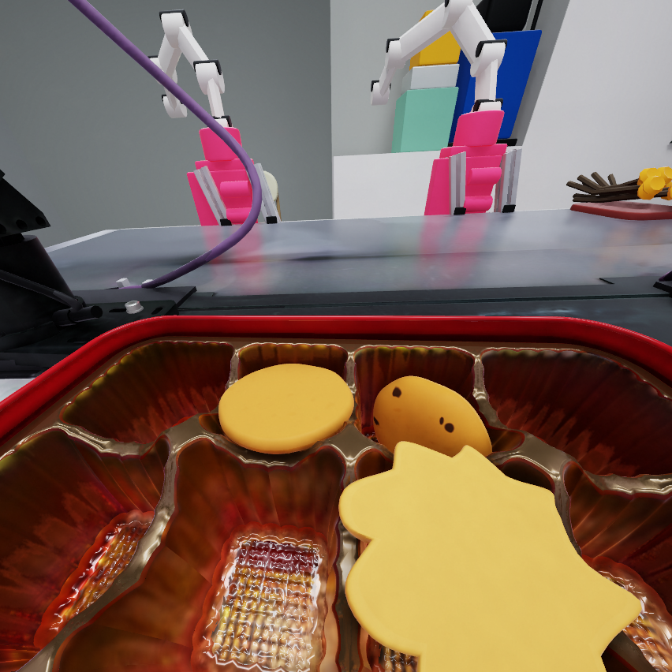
- the golden round cookie @ <276, 408> camera range (cm): 7.3
- the golden flower cookie @ <453, 576> camera range (cm): 4.1
- distance the golden flower cookie @ <453, 576> to the golden round cookie @ <276, 408> (cm): 5.2
